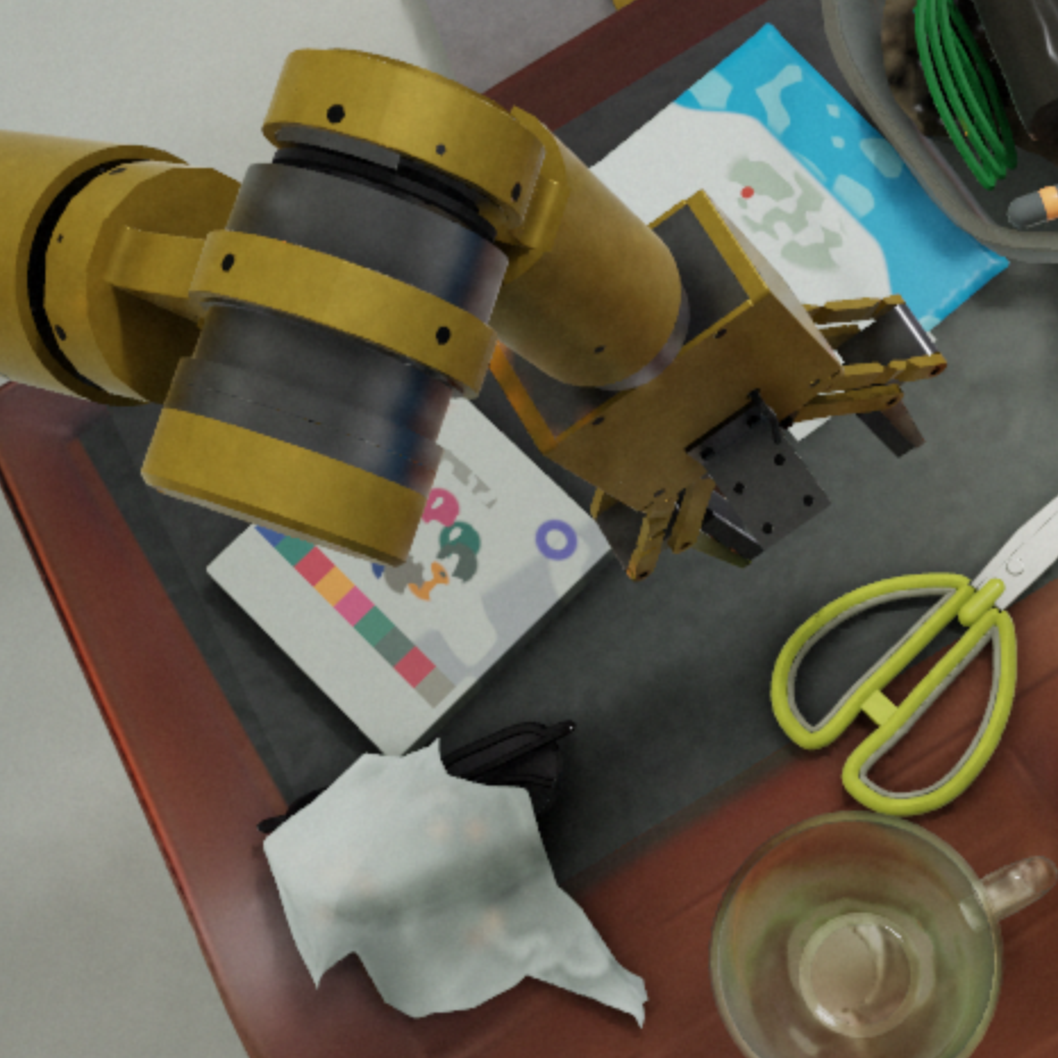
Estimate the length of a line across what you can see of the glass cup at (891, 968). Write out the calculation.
Actual size ≈ 10.9 cm
Edge pixels: (713, 920), (998, 998)
Size in the image = sqrt((998 - 713)^2 + (998 - 920)^2) = 295 px
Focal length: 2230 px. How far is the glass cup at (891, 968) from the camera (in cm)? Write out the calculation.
Depth = focal length * actual size / size in the image = 2230 * 10.9 / 295 = 82.4 cm
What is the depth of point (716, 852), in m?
0.923
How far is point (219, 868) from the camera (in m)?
0.944
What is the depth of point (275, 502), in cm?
47.4
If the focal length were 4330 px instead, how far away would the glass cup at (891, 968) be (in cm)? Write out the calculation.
Depth = focal length * actual size / size in the image = 4330 * 10.9 / 295 = 160.0 cm
